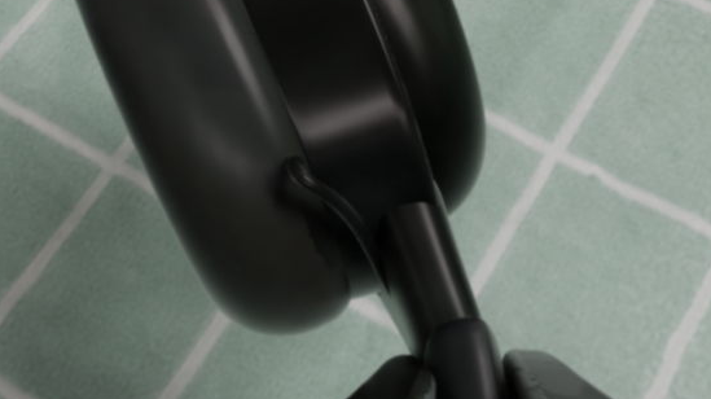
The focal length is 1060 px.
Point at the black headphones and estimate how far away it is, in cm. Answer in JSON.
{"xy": [249, 13], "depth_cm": 10.9}
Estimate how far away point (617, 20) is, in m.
0.232
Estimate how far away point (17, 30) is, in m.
0.236
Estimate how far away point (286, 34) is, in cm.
10.9
